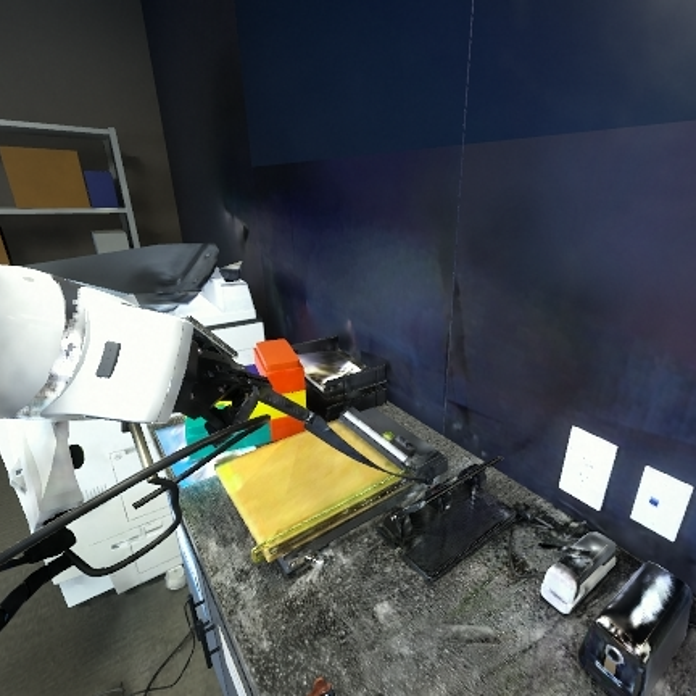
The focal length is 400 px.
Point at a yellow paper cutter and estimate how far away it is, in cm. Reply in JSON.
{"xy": [302, 472], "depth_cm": 86.1}
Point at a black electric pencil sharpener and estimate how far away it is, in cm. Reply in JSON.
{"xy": [635, 667], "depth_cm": 48.9}
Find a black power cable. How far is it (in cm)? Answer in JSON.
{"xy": [522, 508], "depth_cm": 82.0}
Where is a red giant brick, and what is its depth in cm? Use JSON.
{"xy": [292, 374], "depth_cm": 101.5}
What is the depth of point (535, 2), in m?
0.660
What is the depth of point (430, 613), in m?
0.629
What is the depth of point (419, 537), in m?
0.747
